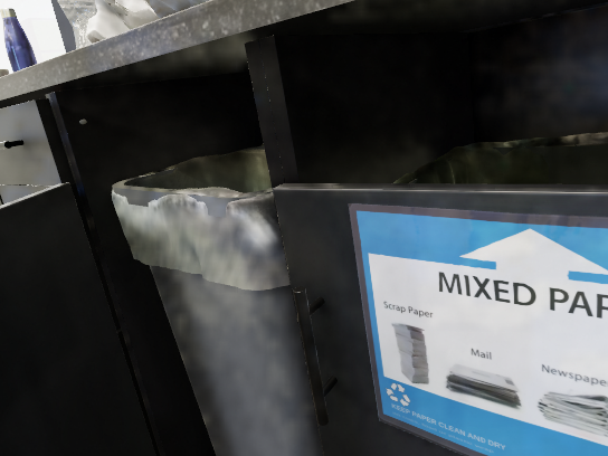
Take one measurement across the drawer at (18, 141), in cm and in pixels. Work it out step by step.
Physical span: about 14.3 cm
Edges: (9, 106), (29, 185)
Apparent span = sqrt((29 - 9)^2 + (185 - 106)^2) = 81 px
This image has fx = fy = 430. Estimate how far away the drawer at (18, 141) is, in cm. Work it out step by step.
Distance from the camera = focal length * physical span / apparent span = 430 * 14.3 / 81 = 75.9 cm
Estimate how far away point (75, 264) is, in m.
0.683
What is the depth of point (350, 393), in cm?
45.8
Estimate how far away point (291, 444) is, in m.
0.640
